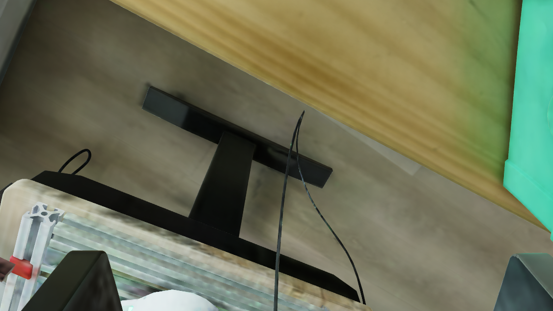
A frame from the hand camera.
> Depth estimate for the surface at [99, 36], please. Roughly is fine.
110 cm.
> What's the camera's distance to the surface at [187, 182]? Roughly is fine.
129 cm.
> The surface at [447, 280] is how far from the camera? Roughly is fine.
145 cm.
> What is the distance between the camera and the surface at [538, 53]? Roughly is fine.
18 cm.
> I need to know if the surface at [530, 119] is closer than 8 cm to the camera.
No.
